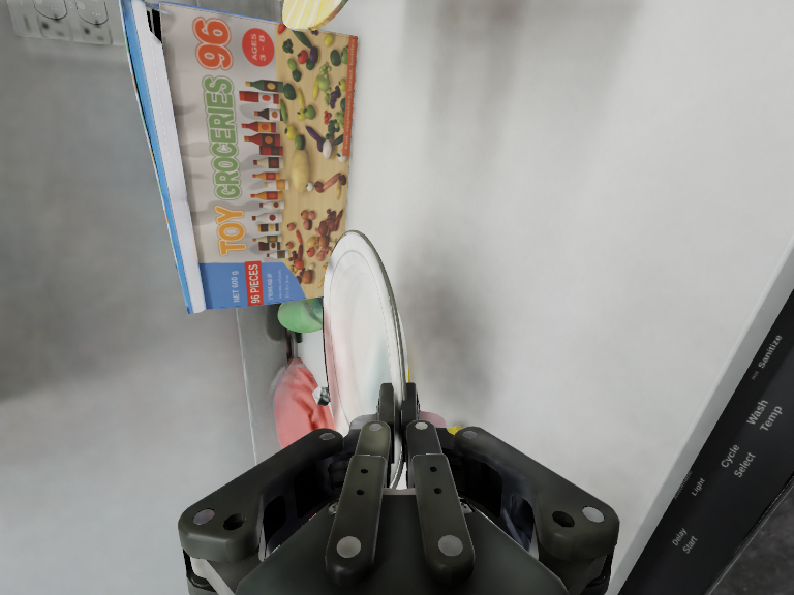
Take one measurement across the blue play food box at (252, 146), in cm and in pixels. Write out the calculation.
True span ≈ 27.6 cm
Opposite edges: (237, 13), (271, 303)
Apparent span = sqrt((271 - 237)^2 + (303 - 13)^2) = 292 px
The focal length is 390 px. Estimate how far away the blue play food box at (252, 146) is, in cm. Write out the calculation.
Depth = focal length * true span / apparent span = 390 * 27.6 / 292 = 36.9 cm
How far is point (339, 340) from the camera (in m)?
0.30
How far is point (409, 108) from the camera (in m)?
0.30
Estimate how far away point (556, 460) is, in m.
0.23
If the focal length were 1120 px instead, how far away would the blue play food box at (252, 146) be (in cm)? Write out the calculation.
Depth = focal length * true span / apparent span = 1120 * 27.6 / 292 = 105.9 cm
